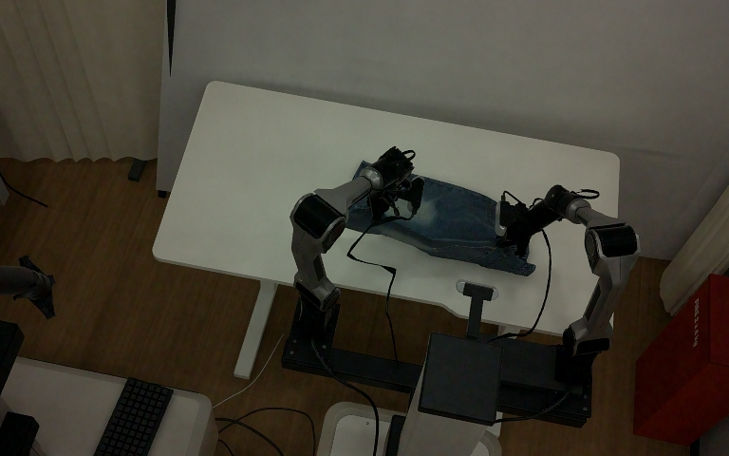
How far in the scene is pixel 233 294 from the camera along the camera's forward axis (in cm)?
304.0

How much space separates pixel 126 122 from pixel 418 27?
1.236 metres

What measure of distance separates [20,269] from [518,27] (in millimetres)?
1352

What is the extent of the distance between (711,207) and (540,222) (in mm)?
1086

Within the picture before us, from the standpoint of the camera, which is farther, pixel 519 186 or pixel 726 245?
pixel 726 245

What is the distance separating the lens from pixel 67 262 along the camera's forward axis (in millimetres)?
3058

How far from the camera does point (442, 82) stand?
8.179 ft

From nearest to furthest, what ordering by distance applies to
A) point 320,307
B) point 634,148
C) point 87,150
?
1. point 320,307
2. point 634,148
3. point 87,150

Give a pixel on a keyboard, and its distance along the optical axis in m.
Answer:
(138,409), 2.381 m

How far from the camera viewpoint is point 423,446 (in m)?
1.614

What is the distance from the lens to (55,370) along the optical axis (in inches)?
96.01

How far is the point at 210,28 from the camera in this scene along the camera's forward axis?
241.6 centimetres

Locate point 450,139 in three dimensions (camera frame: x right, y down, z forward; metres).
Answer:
(0.247, -0.255, 2.528)

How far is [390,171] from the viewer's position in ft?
6.056

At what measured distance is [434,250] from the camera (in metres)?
2.248

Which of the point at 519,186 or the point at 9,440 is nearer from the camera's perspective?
the point at 9,440

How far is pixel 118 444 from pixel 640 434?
1.646 meters

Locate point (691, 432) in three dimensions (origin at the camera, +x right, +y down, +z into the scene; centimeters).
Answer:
(103.0, 64.4, 276.9)
